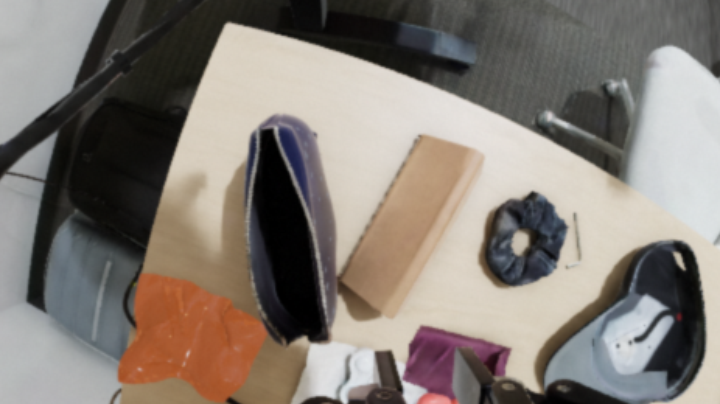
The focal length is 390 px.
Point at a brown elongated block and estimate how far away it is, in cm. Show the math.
Location: (431, 195)
Endpoints: (366, 301), (457, 143)
Apparent size = sqrt((457 - 366)^2 + (301 - 143)^2) = 182 px
True size ≈ 16.0 cm
Depth = focal length * true size / apparent size = 390 * 16.0 / 182 = 34.3 cm
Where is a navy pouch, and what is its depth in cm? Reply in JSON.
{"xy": [274, 174], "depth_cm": 35.6}
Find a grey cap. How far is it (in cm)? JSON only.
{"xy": [636, 355], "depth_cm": 40.0}
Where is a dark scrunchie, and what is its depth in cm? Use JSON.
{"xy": [545, 263], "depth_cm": 36.2}
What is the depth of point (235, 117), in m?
0.36
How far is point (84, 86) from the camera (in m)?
0.09
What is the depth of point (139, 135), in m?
0.87
